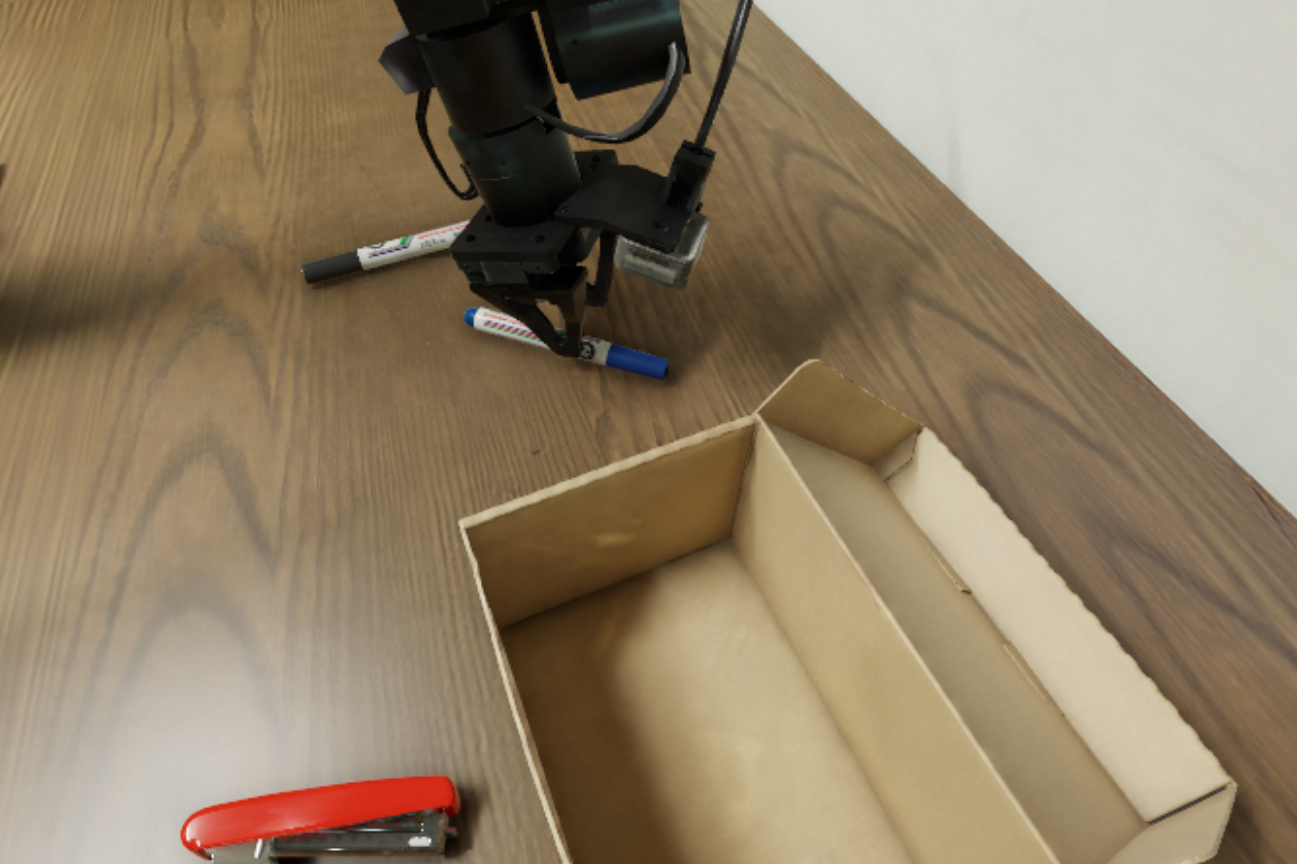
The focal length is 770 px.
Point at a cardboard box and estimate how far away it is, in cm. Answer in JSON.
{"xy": [787, 701], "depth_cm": 35.5}
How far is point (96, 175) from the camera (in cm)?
63.2
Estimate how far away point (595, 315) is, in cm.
53.1
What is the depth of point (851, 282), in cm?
56.1
